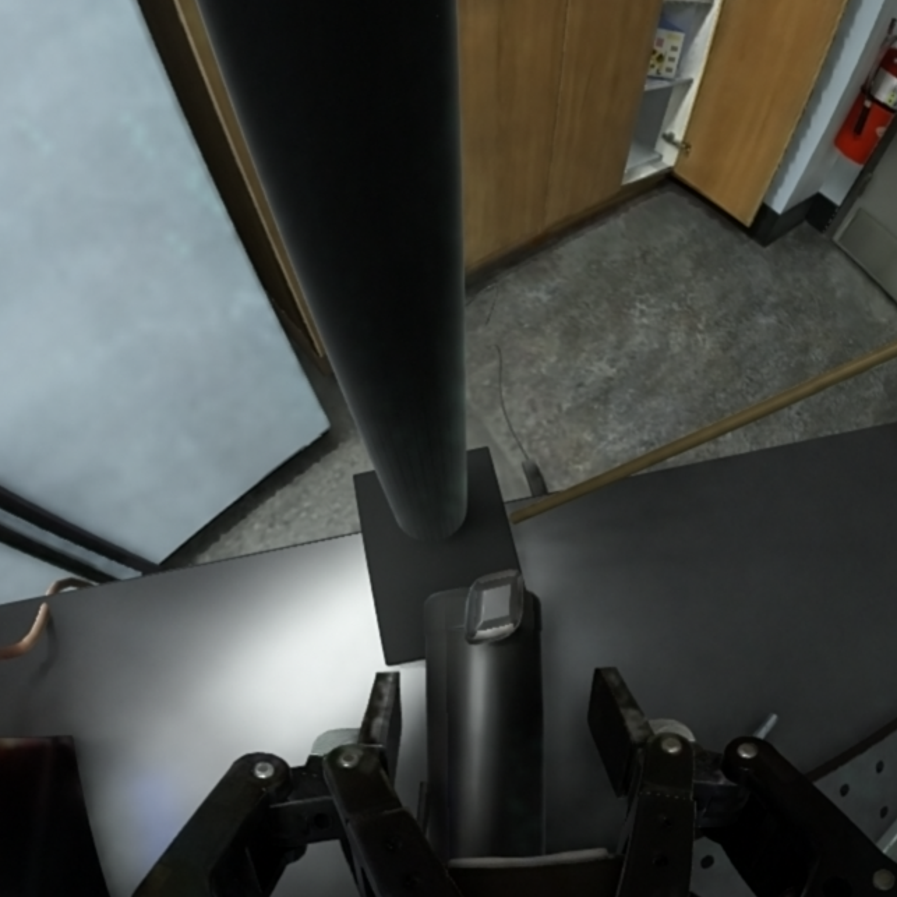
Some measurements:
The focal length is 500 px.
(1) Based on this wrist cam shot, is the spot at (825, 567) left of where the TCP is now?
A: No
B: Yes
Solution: A
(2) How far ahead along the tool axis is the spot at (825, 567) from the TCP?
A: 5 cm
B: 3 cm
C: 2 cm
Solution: A
